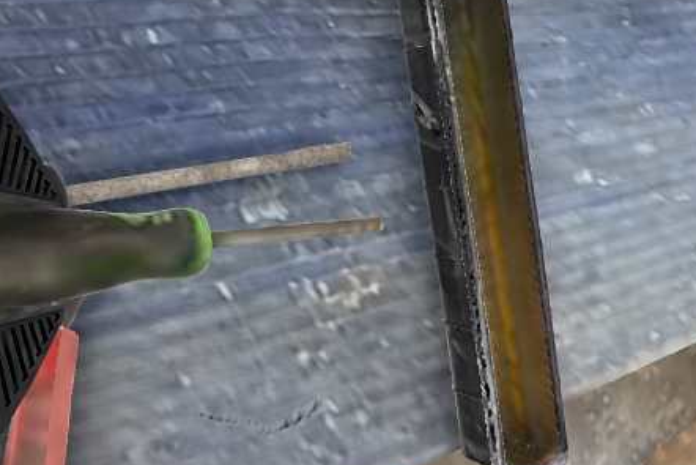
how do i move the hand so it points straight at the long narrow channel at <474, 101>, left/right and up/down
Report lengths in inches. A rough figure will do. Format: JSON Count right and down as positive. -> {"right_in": 6, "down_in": -3}
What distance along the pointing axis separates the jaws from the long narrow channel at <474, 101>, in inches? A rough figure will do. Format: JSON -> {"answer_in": 5}
